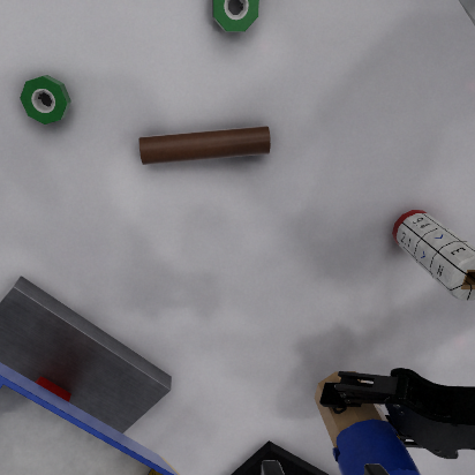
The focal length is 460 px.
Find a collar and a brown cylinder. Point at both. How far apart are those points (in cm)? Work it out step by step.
Collar: at (220, 15), depth: about 26.3 cm
Brown cylinder: at (235, 136), depth: about 29.2 cm
Gap in the image plane: about 6.2 cm
Depth gap = 29.2 - 26.3 = 2.9 cm
Straight-line distance = sqrt(gap in the image plane^2 + depth gap^2) = sqrt(6.2^2 + 2.9^2) = 6.8 cm
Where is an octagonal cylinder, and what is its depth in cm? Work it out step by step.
Pixel: (470, 281)
Opposite edges: (430, 274), (457, 235)
Size in the image = sqrt((457 - 430)^2 + (274 - 235)^2) = 47 px
Actual size: about 3.0 cm
Depth = focal length * actual size / size in the image = 460 * 3.0 / 47 = 29.4 cm
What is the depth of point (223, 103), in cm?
29.7
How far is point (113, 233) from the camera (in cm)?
33.4
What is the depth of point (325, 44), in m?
0.285
